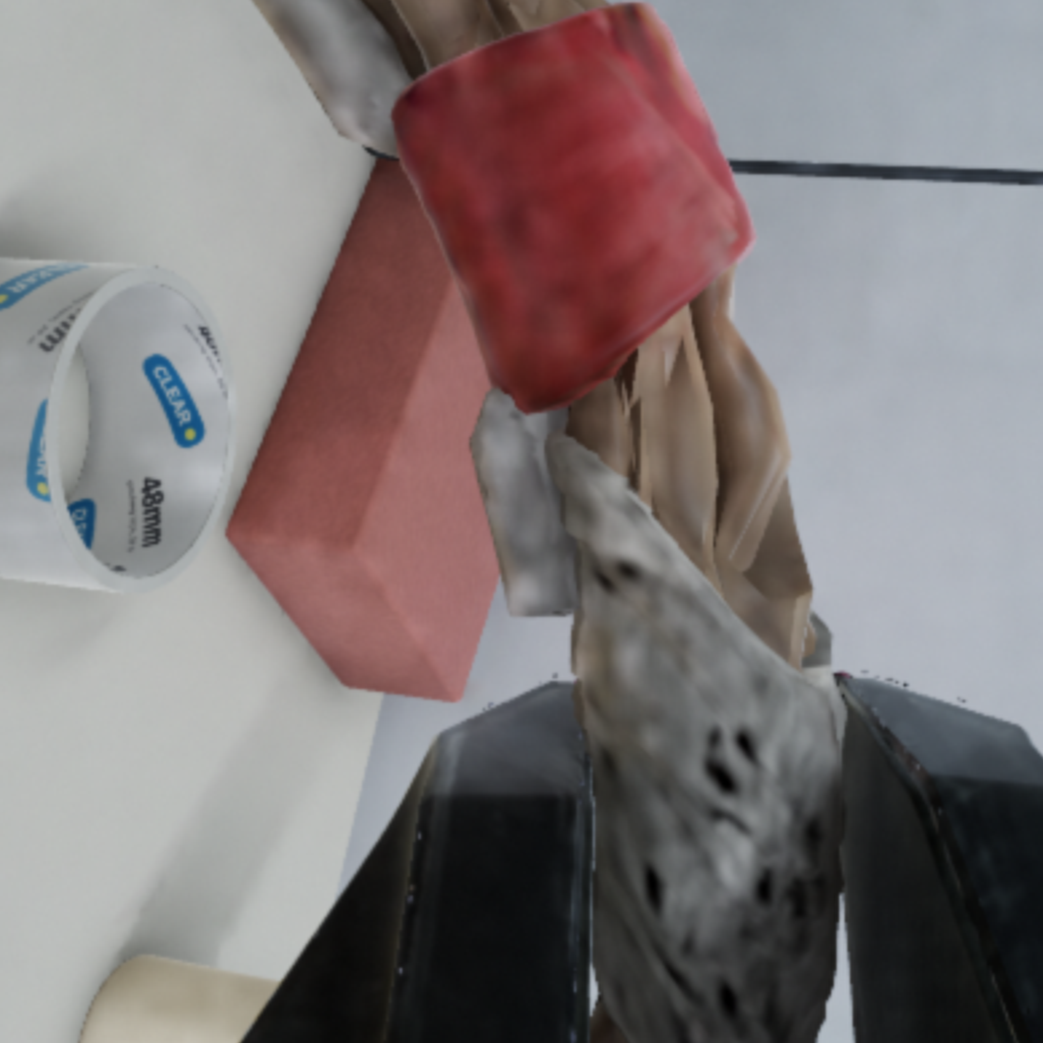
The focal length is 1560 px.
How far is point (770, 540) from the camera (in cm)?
8.3
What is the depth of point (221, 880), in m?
0.56
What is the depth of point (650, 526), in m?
0.08
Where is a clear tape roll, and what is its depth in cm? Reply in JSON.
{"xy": [146, 424], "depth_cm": 45.6}
